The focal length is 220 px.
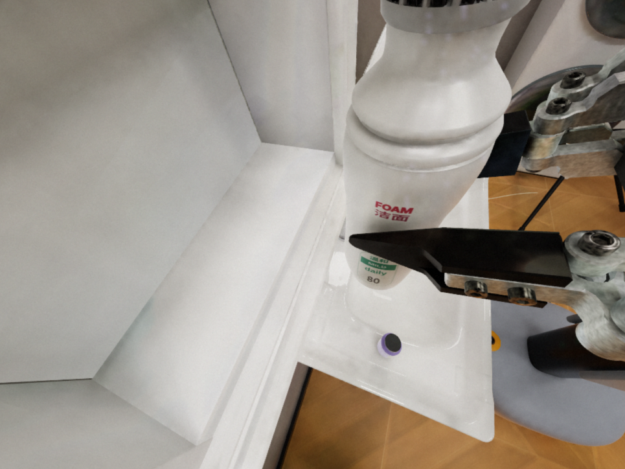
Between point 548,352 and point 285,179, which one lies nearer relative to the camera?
point 285,179

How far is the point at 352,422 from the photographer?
105.6 centimetres

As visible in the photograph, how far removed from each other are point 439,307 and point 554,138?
665mm

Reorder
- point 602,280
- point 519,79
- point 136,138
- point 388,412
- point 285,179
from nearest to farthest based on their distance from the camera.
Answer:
point 602,280, point 136,138, point 285,179, point 388,412, point 519,79

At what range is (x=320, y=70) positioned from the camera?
17.9 cm

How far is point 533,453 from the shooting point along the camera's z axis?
0.920 m

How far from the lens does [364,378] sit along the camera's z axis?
49.4 cm

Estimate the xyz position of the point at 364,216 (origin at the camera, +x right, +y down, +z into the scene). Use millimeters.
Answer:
(20, -7, 81)

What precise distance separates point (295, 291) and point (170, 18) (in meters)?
0.212

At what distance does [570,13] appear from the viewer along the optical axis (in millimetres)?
1016

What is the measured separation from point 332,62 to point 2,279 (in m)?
0.236

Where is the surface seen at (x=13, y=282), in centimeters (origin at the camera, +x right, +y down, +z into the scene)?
(-14.8, 2.4, 10.9)

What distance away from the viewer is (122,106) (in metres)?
0.133

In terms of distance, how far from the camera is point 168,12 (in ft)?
0.473

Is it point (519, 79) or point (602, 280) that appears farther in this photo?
point (519, 79)

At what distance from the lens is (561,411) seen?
828 millimetres

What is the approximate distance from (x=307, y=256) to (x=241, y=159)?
0.133 m
